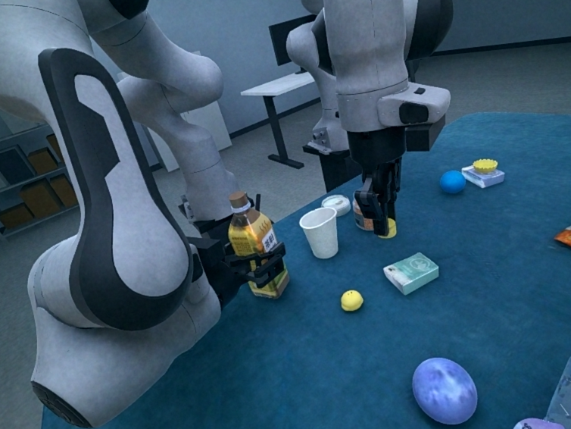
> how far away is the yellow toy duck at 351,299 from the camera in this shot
approximately 0.483 m
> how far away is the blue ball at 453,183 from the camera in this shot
approximately 0.673 m
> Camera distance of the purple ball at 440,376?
approximately 0.321 m
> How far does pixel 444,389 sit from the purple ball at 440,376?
approximately 0.013 m
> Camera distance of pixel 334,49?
approximately 0.355 m
